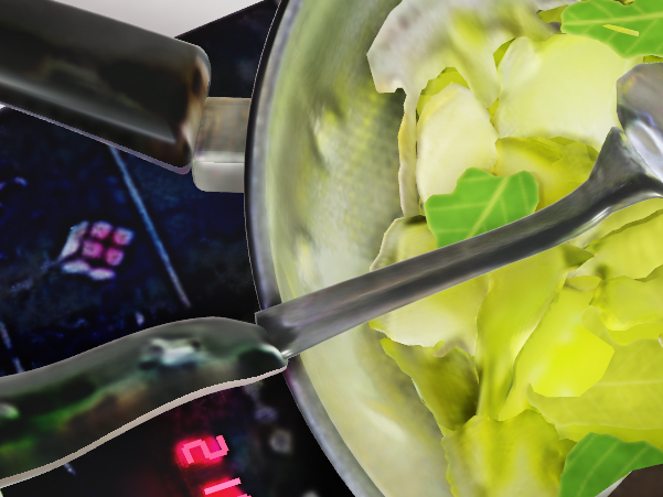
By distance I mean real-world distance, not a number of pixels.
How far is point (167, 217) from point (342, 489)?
0.10m

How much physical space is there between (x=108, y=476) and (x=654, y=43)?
0.662 ft

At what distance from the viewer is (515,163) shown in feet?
3.08

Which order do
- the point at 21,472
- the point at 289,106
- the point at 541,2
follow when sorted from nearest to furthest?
the point at 21,472 < the point at 289,106 < the point at 541,2

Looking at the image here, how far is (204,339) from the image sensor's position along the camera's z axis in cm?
82.5

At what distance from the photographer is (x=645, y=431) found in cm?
89.8

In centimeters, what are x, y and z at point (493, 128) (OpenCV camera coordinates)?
(4.7, -3.5, 93.9)

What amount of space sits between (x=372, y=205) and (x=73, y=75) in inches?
4.52

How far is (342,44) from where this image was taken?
92.0 cm

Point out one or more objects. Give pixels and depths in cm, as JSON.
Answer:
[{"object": "chopped cabbage", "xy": [522, 311], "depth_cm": 89.9}]

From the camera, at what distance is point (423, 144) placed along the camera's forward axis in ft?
3.06

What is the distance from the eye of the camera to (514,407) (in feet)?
2.95

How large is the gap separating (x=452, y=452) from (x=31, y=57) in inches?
6.44

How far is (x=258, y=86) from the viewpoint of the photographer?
0.87 meters

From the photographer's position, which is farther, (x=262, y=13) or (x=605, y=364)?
(x=262, y=13)

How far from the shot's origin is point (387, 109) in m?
0.94

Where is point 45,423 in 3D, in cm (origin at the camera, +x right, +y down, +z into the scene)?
(-7.1, 4.4, 80.7)
